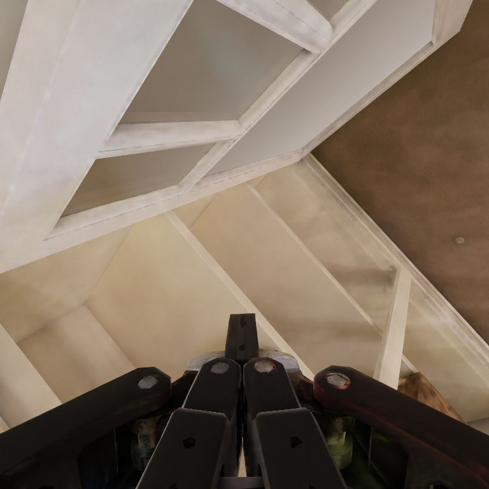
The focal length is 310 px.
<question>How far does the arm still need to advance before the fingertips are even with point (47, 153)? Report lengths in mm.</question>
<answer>65mm</answer>
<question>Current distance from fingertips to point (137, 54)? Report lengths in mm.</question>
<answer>146mm</answer>
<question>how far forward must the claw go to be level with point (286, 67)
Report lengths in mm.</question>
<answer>224mm</answer>
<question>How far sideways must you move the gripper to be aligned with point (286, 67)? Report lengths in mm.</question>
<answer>Right: 43mm</answer>
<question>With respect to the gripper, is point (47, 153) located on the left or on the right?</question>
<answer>Left</answer>
